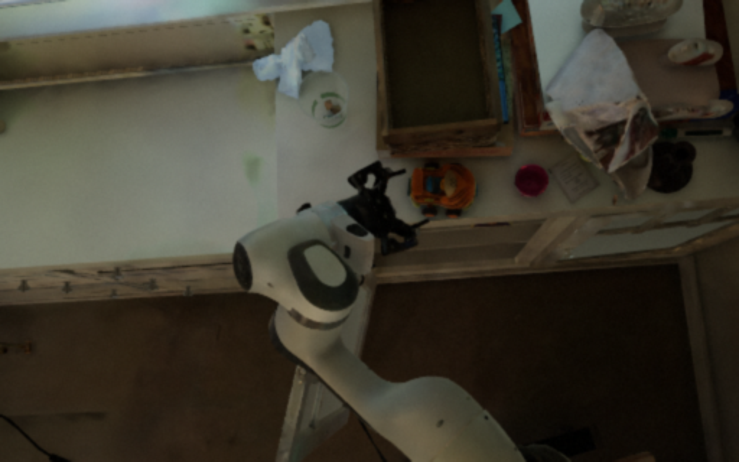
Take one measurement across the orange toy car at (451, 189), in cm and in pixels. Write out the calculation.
Actual span ≈ 12.3 cm
Endpoints: (408, 187), (477, 191)
Span in the image = √((477 − 408)² + (191 − 187)²) = 69 px
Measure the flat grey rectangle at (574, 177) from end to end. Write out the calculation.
Actual span ≈ 7.9 cm
Endpoints: (561, 158), (585, 194)
Span in the image = √((585 − 561)² + (194 − 158)²) = 43 px
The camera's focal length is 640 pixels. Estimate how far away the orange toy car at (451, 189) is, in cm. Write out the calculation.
Depth = focal length × actual span / span in the image = 640 × 12.3 / 69 = 114.1 cm
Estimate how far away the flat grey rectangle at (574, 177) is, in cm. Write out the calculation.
Depth = focal length × actual span / span in the image = 640 × 7.9 / 43 = 117.6 cm
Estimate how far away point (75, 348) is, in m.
2.338
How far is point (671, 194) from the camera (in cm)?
114.1
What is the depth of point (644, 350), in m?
2.123
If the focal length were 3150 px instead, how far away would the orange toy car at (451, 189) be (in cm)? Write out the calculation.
Depth = focal length × actual span / span in the image = 3150 × 12.3 / 69 = 561.5 cm
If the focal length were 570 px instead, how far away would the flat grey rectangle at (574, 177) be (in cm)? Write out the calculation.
Depth = focal length × actual span / span in the image = 570 × 7.9 / 43 = 104.7 cm
